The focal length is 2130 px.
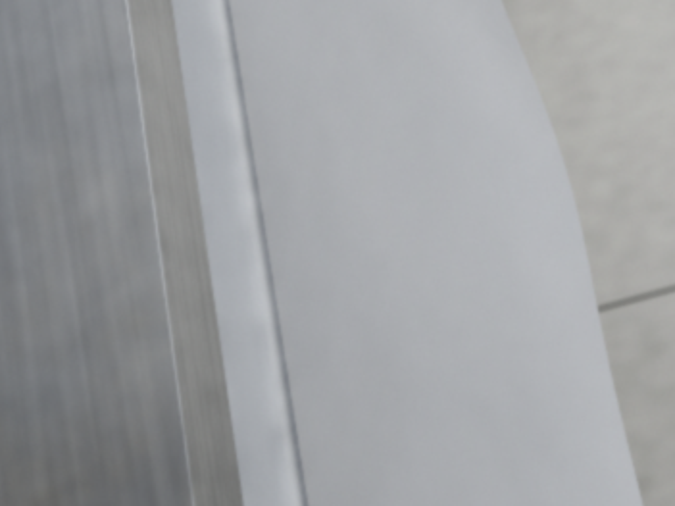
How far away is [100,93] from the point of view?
0.678 feet

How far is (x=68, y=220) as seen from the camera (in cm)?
20.4

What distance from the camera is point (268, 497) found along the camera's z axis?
0.353 metres

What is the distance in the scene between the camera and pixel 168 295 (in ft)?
0.648

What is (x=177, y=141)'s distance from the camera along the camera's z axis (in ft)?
0.693

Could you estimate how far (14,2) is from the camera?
0.702 feet

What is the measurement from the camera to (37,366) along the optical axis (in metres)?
0.200
